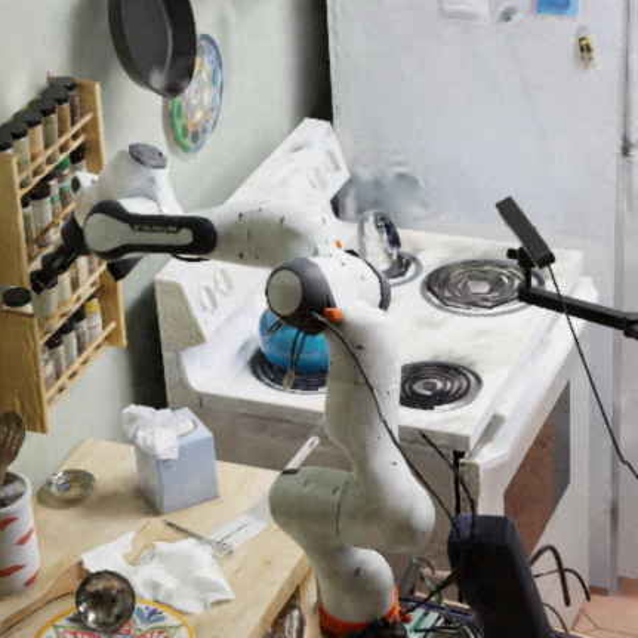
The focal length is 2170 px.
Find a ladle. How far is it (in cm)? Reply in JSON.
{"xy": [108, 597], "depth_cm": 356.7}
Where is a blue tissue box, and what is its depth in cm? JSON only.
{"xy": [166, 432], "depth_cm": 380.6}
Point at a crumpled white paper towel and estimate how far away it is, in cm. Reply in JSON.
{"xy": [185, 579], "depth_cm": 360.3}
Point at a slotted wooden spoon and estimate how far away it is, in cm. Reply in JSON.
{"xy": [9, 453], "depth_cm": 365.7}
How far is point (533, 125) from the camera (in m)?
4.555
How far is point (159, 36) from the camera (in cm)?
395.6
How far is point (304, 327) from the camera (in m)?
3.198
